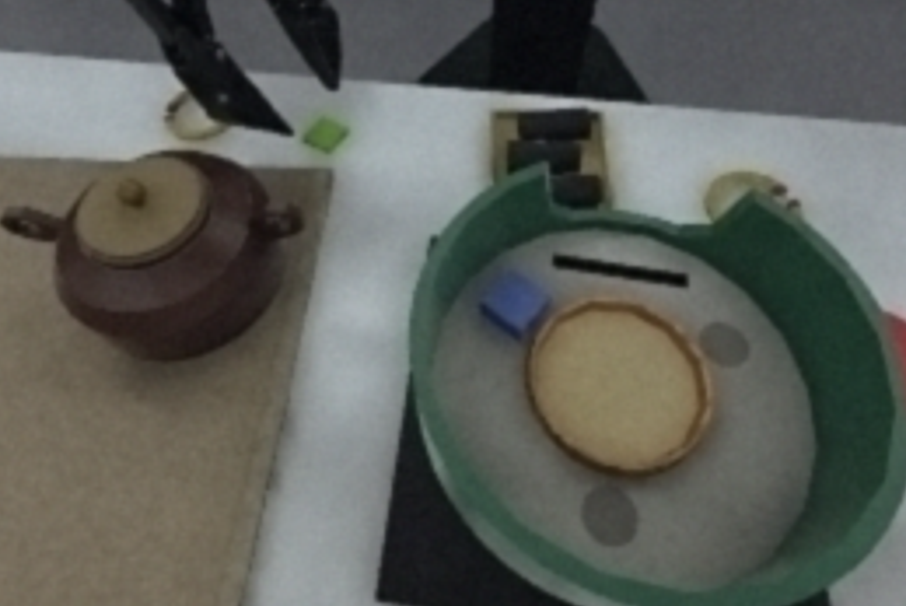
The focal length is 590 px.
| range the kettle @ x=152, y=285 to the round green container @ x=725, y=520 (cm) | 26.6 |
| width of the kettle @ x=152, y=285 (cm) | 12.5 |
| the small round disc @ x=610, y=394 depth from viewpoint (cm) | 25.4 |
